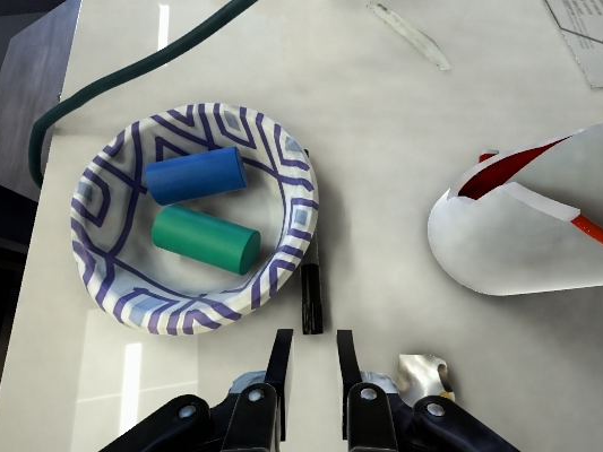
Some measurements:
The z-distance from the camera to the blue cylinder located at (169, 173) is 0.19 m.
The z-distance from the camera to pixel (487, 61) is 0.25 m.
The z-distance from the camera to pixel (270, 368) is 0.10 m.
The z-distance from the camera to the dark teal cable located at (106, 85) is 0.21 m.
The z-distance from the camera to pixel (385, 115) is 0.23 m.
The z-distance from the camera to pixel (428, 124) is 0.23 m.
